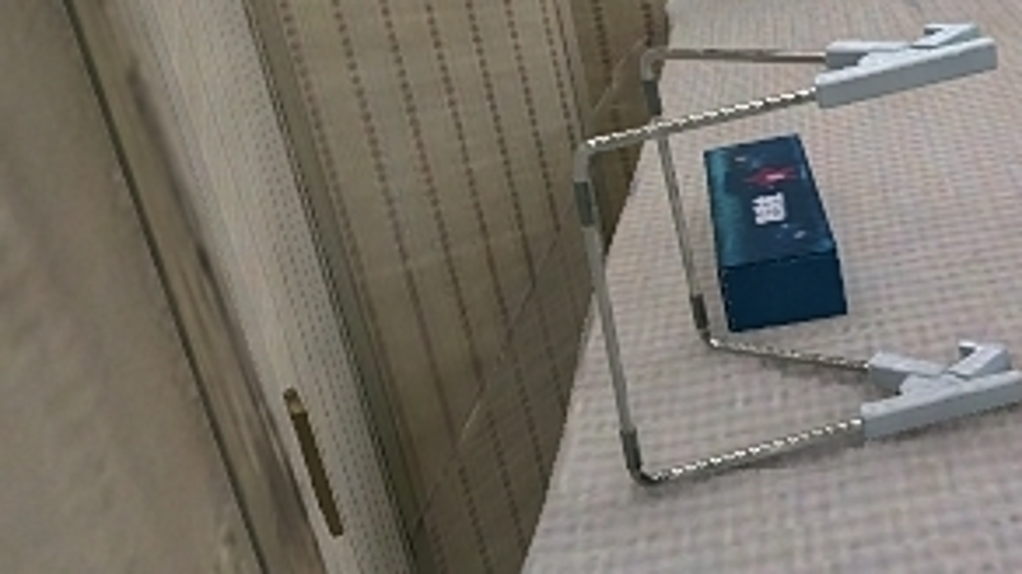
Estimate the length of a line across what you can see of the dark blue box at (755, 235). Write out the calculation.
Physical size ≈ 5.8 cm
Endpoints: (714, 242), (829, 223)
Size in pixels = √((829 − 714)² + (242 − 223)²) = 117 px
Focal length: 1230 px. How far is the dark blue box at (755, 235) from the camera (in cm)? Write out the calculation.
Distance = focal length × physical size ÷ size in pixels = 1230 × 5.8 ÷ 117 = 61.0 cm
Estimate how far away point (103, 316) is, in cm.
33.6
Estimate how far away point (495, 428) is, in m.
1.031
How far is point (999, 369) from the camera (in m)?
0.523
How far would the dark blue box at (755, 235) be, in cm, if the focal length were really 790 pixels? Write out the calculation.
Distance = focal length × physical size ÷ size in pixels = 790 × 5.8 ÷ 117 = 39.2 cm
